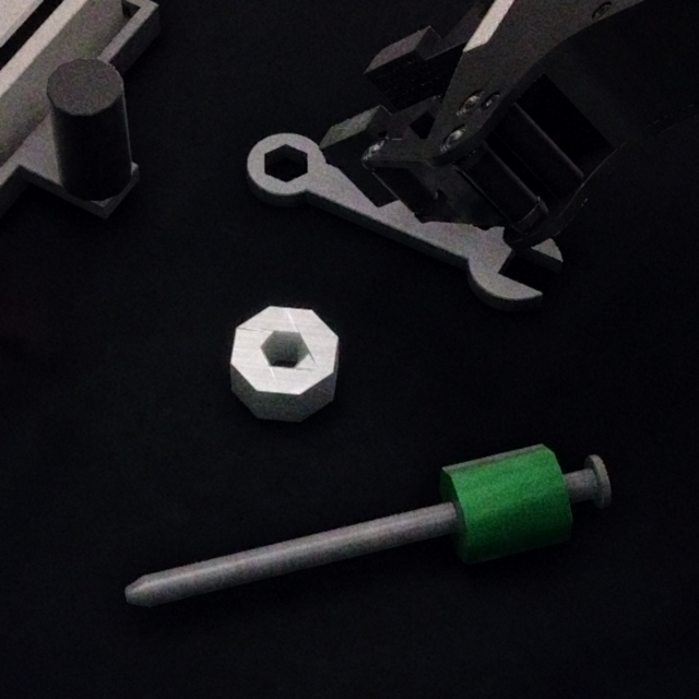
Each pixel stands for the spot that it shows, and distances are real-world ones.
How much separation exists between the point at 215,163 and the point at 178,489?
0.09 m

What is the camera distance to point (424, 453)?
1.591ft

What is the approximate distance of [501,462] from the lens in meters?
0.46

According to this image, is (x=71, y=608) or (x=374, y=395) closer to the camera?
(x=71, y=608)

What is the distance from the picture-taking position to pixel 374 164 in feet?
1.47

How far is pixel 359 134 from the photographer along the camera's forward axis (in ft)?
1.53

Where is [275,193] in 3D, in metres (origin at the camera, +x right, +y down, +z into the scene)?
(-0.017, -0.035, 0.517)

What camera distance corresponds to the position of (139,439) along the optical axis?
0.49m

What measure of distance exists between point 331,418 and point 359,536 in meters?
0.04

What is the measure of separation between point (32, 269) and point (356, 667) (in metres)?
0.12

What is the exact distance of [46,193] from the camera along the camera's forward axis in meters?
0.52

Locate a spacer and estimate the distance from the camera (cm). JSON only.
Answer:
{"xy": [270, 346], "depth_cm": 48.9}

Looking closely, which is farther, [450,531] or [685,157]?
[685,157]

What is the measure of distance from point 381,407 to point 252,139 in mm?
80

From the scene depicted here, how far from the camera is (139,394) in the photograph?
493 mm

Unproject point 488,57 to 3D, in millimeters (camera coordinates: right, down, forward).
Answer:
(26, -55, 428)

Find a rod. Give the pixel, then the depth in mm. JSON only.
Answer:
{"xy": [488, 497], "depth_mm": 457}

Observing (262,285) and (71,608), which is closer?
(71,608)

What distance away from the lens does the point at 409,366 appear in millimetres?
498
